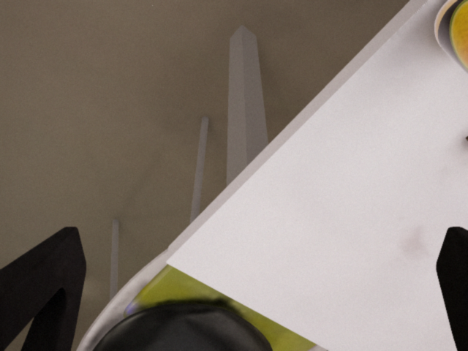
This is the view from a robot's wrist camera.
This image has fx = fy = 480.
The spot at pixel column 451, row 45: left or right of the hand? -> right
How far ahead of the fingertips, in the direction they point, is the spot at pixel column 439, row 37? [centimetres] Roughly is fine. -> roughly 28 cm
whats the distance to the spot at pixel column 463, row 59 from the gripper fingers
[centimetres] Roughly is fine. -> roughly 27 cm
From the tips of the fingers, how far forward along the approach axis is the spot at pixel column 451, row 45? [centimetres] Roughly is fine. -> roughly 25 cm
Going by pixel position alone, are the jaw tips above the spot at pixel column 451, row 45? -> no
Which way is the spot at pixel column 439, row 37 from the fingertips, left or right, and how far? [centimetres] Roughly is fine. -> right by 15 cm
